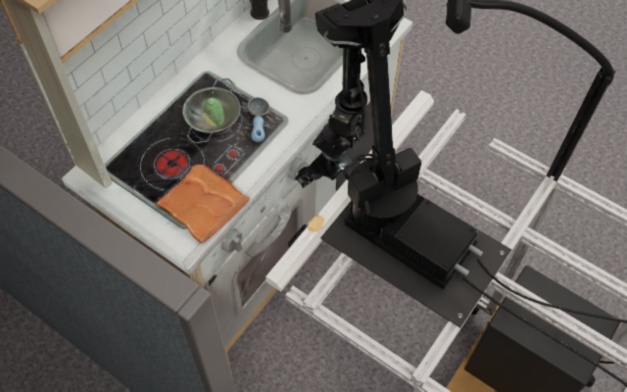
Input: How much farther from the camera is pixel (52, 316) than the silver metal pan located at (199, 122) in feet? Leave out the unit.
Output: 1.0
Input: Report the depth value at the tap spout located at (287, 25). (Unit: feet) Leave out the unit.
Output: 4.3
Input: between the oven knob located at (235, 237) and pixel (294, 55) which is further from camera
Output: pixel (294, 55)
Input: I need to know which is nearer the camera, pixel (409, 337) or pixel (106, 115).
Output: pixel (106, 115)
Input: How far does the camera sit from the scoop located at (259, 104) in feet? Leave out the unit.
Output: 4.3
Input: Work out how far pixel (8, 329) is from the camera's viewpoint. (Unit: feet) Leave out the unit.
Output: 5.8
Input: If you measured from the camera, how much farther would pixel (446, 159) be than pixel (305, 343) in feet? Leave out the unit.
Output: 0.9
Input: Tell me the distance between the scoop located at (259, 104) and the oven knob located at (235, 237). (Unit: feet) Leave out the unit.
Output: 0.8
